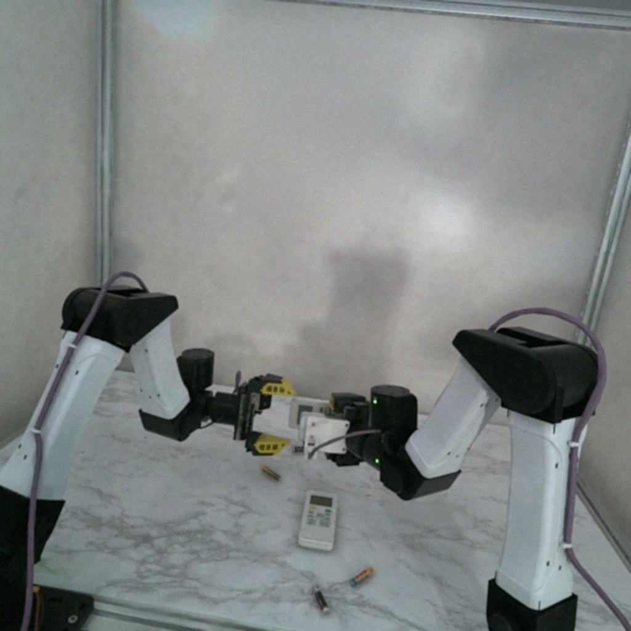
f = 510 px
the spot at 608,429 depth (from camera): 1078 mm
distance from camera to the spot at 384,461: 692 mm
estimated depth of the spot at 176,306: 737 mm
the white remote control at pixel 318,529 vs the spot at 520,535 closest: The spot at 520,535
the spot at 503,419 depth estimate: 1303 mm
